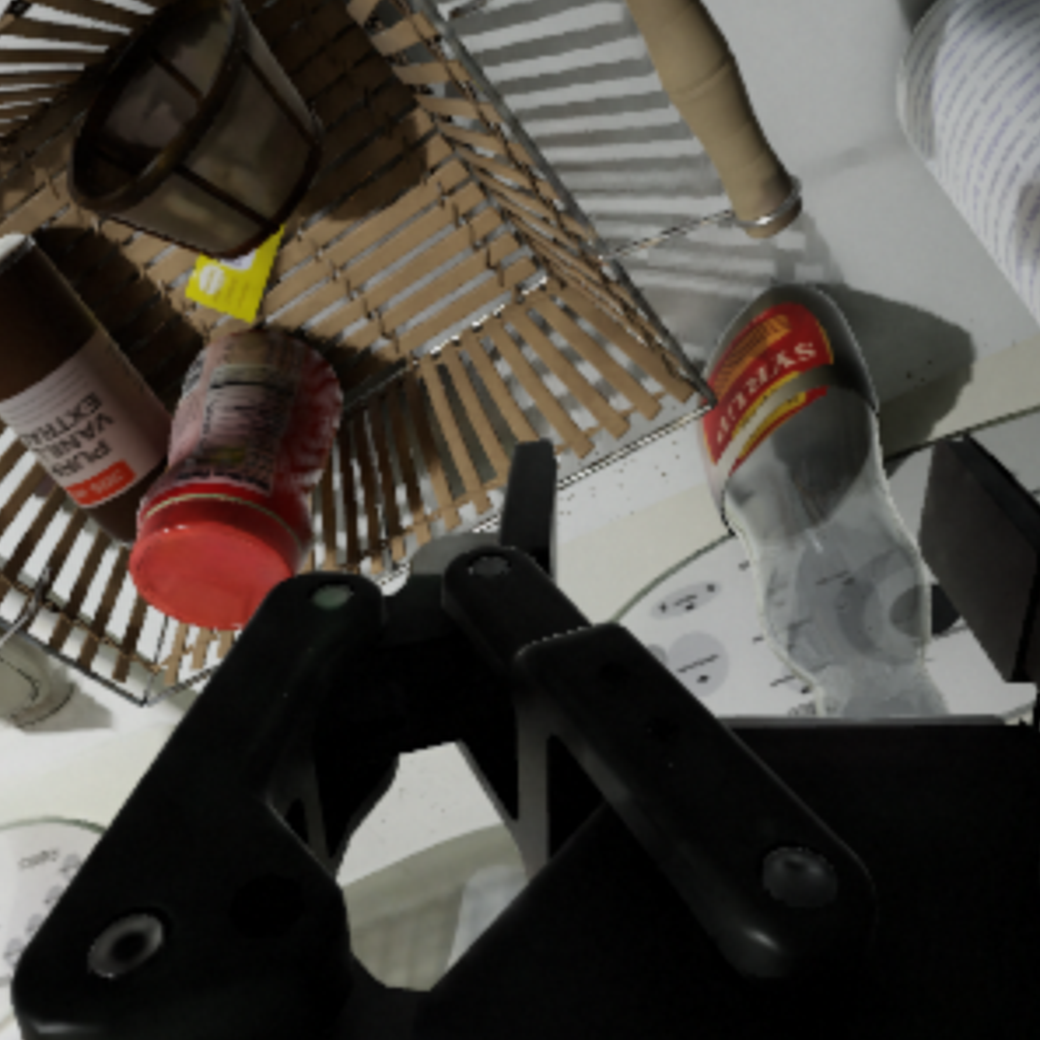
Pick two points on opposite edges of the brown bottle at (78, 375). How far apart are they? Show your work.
Real span ~ 5.4 cm
Opposite edges: (14, 431), (115, 344)
Span in the image = sqrt((115 - 14)**2 + (431 - 344)**2) = 133 px
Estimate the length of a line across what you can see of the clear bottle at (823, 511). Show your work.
Real span ~ 6.7 cm
Opposite edges: (735, 538), (889, 492)
Span in the image = sqrt((889 - 735)**2 + (538 - 492)**2) = 161 px
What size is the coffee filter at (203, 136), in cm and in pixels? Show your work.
Real span ~ 8.1 cm
Opposite edges: (153, 237), (256, 32)
Span in the image = sqrt((256 - 153)**2 + (237 - 32)**2) = 229 px
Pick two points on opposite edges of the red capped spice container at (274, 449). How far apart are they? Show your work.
Real span ~ 6.6 cm
Opposite edges: (171, 423), (326, 458)
Span in the image = sqrt((326 - 171)**2 + (458 - 423)**2) = 159 px
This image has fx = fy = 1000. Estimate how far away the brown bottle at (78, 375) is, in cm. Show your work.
Distance = focal length * real span / span in the image = 1000 * 5.4 / 133 = 40.6 cm
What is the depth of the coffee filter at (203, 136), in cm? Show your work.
Distance = focal length * real span / span in the image = 1000 * 8.1 / 229 = 35.4 cm
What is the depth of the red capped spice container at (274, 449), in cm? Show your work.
Distance = focal length * real span / span in the image = 1000 * 6.6 / 159 = 41.5 cm
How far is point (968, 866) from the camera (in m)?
0.082
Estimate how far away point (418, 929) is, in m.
0.911
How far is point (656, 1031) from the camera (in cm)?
6.8
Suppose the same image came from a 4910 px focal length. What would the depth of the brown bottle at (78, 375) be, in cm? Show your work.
Distance = focal length * real span / span in the image = 4910 * 5.4 / 133 = 199.4 cm
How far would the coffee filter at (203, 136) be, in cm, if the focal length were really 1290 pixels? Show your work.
Distance = focal length * real span / span in the image = 1290 * 8.1 / 229 = 45.6 cm
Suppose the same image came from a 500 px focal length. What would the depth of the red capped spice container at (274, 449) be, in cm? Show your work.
Distance = focal length * real span / span in the image = 500 * 6.6 / 159 = 20.8 cm
